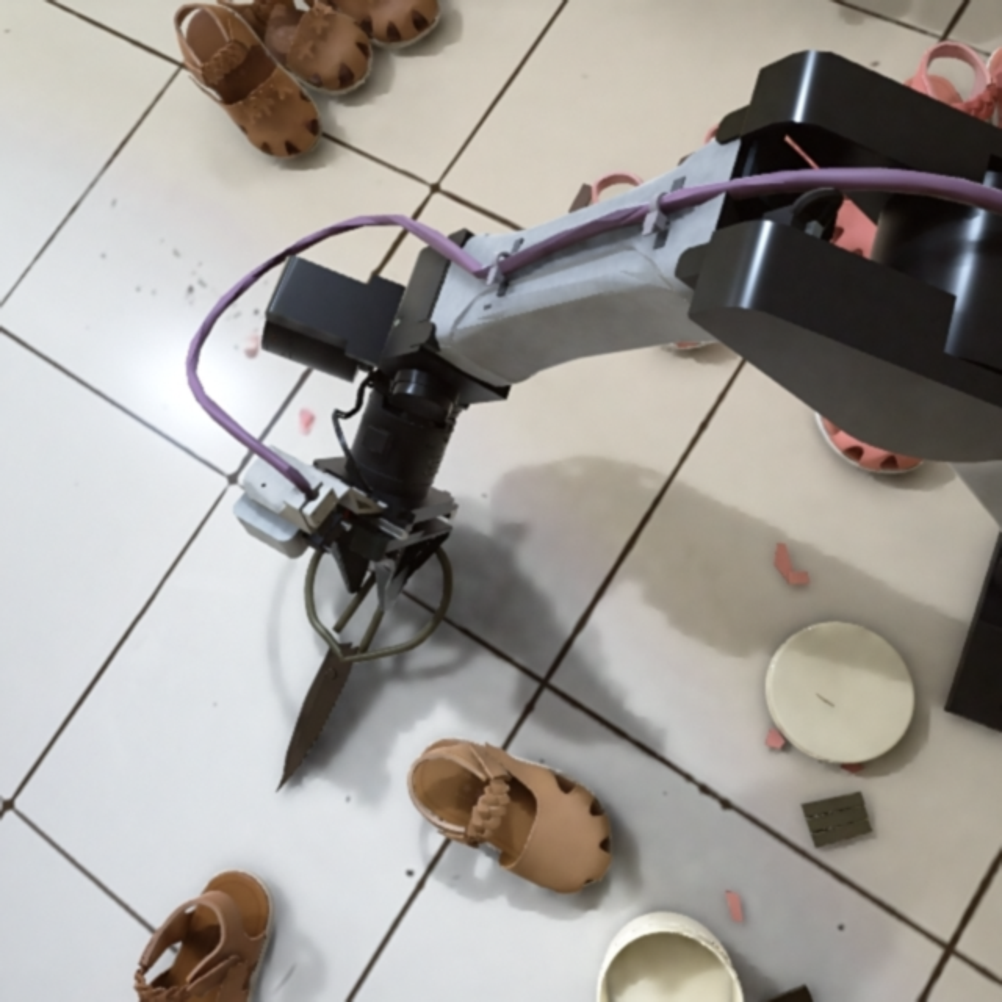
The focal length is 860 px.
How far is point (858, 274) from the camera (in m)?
0.257
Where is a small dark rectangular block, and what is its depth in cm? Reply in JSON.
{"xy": [839, 822], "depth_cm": 56.1}
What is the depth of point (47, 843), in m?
0.654
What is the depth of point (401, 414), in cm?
51.8
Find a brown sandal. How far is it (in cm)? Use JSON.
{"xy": [556, 825], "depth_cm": 55.4}
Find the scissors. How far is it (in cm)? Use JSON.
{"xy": [326, 681], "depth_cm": 62.4}
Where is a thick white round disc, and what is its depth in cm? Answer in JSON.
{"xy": [854, 697], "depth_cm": 57.0}
